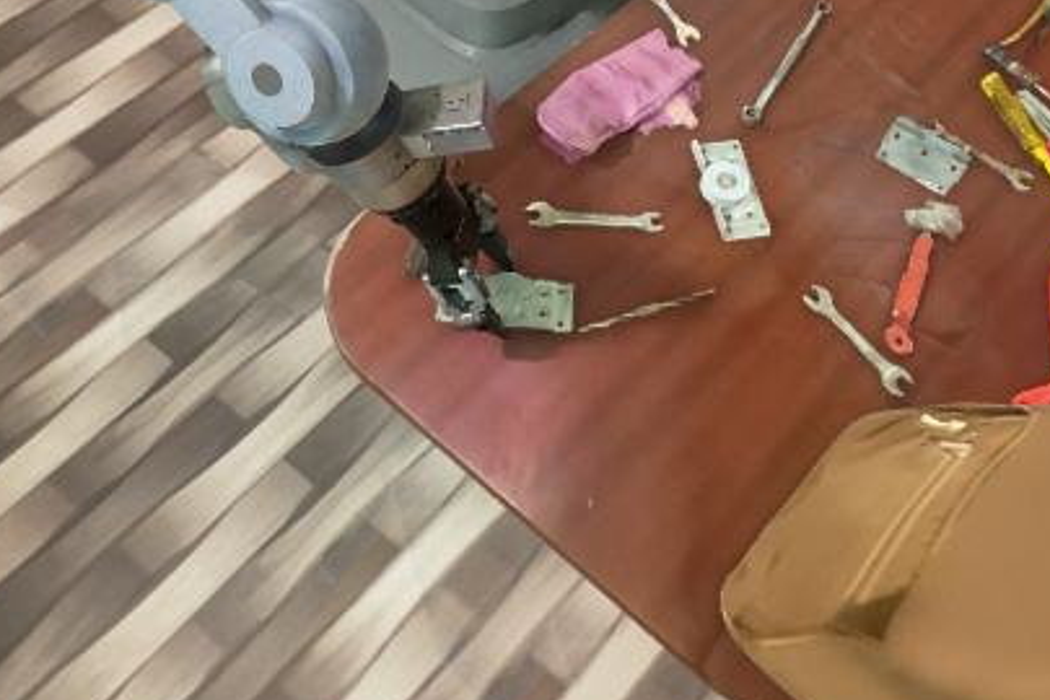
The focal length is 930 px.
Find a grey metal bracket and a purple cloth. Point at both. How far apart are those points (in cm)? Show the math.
Grey metal bracket: pixel (932, 177), depth ≈ 93.8 cm
Purple cloth: pixel (644, 92), depth ≈ 93.7 cm
Gap across the image ≈ 30.4 cm
Depth gap = 93.8 − 93.7 = 0.1 cm
Straight-line distance = √(gap across the image² + depth gap²) = √(30.4² + 0.1²) = 30.4 cm
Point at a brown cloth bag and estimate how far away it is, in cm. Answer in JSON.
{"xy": [1015, 613], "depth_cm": 52.1}
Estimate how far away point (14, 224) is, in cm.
134.8
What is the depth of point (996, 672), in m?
0.503
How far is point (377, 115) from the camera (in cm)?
60.8
